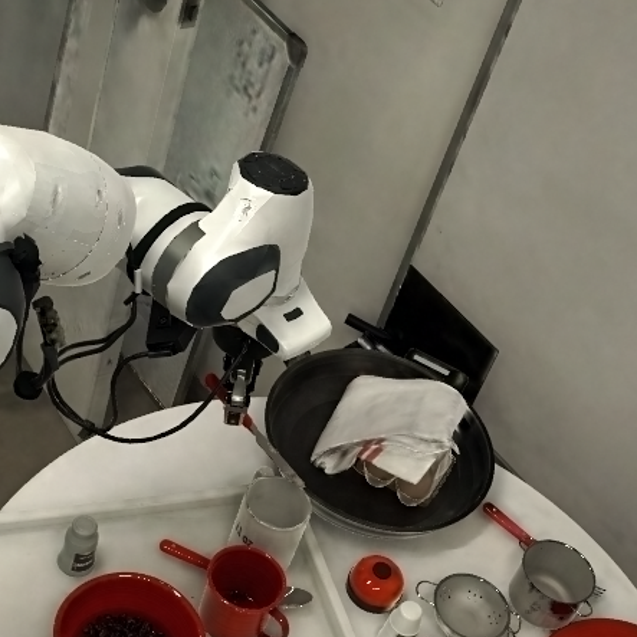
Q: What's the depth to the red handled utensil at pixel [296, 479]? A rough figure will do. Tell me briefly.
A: 1.6 m from the camera.
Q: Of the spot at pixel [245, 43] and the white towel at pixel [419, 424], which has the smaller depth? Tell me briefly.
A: The white towel at pixel [419, 424] is nearer.
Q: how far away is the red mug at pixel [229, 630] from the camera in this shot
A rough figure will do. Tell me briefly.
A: The depth is 1.6 m.
